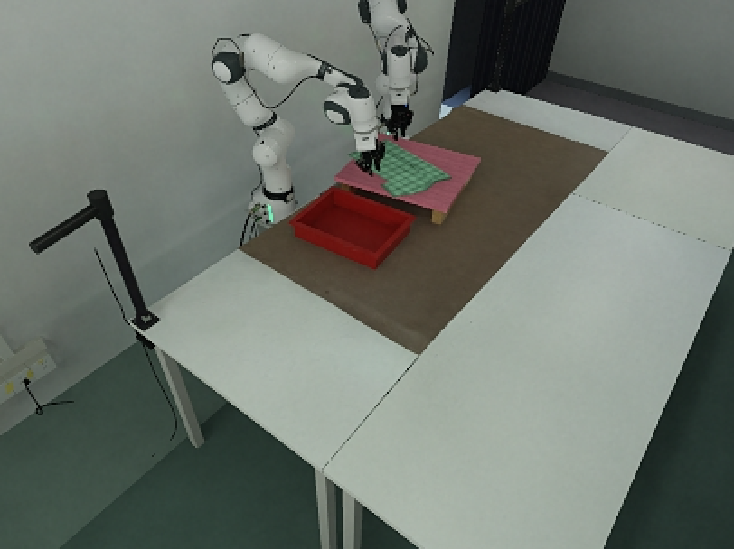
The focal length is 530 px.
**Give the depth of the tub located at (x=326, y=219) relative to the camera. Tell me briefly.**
Close to 6.8 feet.

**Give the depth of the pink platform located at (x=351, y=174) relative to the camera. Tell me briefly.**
Close to 7.1 feet.

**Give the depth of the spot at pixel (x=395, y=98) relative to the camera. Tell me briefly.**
Close to 6.6 feet.

